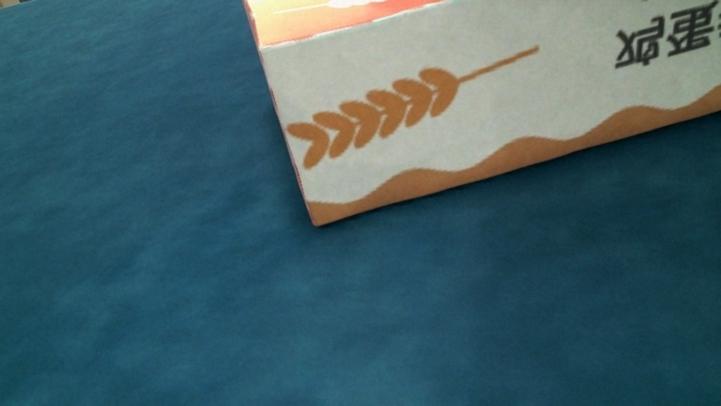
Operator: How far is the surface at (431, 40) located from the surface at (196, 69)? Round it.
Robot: 6 inches
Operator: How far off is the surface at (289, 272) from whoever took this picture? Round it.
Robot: 6 inches
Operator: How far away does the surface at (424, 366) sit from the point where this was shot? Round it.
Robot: 5 inches
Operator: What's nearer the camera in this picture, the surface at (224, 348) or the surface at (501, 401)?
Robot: the surface at (501, 401)
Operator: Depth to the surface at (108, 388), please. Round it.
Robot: 5 inches
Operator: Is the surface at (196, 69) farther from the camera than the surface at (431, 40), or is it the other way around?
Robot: the surface at (196, 69)
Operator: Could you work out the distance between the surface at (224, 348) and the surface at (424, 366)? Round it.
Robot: 2 inches
